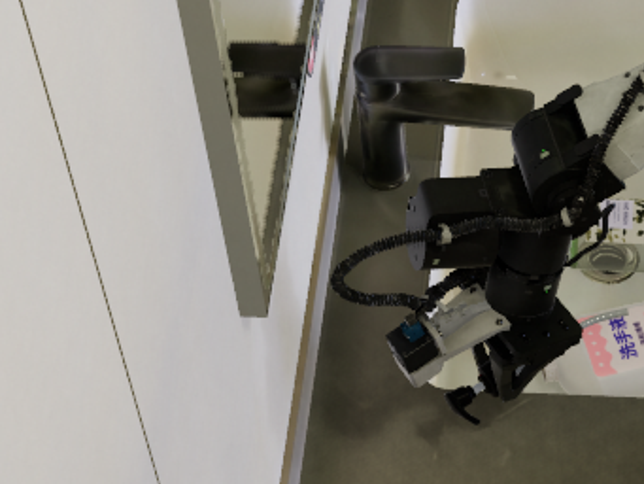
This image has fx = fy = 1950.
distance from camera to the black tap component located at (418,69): 1.8 m.
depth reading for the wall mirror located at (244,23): 1.3 m.
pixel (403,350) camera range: 1.5 m.
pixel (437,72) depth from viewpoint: 1.8 m.
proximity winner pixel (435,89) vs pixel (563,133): Pixel (563,133).
